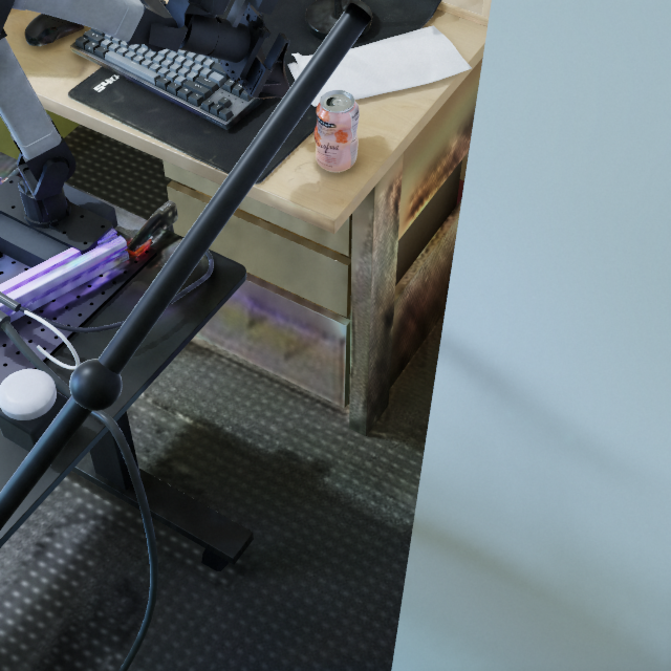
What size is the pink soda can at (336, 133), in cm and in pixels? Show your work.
Real size: about 12.9 cm
Endpoints: (335, 172), (338, 90)
Size in pixels = sqrt((338 - 335)^2 + (172 - 90)^2) = 82 px
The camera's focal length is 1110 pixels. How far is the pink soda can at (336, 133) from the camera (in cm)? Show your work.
Depth = focal length * real size / size in pixels = 1110 * 12.9 / 82 = 174.6 cm
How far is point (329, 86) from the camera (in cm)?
189.8
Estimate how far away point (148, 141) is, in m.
1.823
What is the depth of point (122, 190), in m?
2.880
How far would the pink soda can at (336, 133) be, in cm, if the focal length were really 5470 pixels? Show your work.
Depth = focal length * real size / size in pixels = 5470 * 12.9 / 82 = 860.5 cm
